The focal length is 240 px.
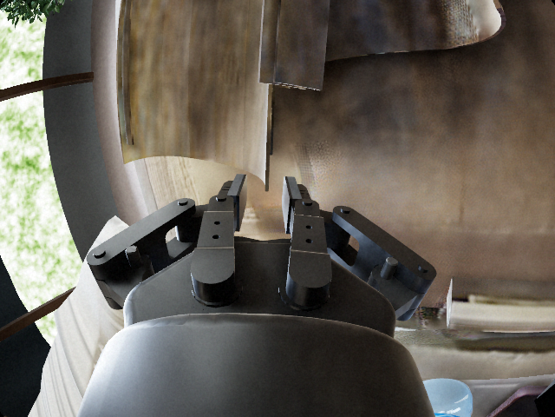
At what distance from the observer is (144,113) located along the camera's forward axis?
0.765 ft

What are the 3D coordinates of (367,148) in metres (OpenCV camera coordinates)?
(0.067, -0.045, 0.165)

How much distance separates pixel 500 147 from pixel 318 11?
0.14 metres

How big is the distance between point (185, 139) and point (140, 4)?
0.18m

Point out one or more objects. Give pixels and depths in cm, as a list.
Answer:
- rectangular sheet (126, 87): 19.4 cm

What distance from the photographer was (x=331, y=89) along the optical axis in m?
0.16

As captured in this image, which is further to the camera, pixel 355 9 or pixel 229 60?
pixel 229 60

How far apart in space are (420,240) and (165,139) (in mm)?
285

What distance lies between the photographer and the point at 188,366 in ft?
0.07

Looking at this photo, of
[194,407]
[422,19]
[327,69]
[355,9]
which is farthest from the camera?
[327,69]

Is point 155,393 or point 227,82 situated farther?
point 227,82

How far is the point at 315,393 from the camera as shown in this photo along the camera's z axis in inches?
0.76

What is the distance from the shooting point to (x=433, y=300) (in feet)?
0.55

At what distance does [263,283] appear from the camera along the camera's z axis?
0.224 ft

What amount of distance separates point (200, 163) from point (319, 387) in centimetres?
28.8

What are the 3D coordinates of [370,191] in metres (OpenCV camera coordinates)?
(0.073, -0.013, 0.175)

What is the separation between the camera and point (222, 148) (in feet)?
0.75

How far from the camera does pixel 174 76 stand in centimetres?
21.9
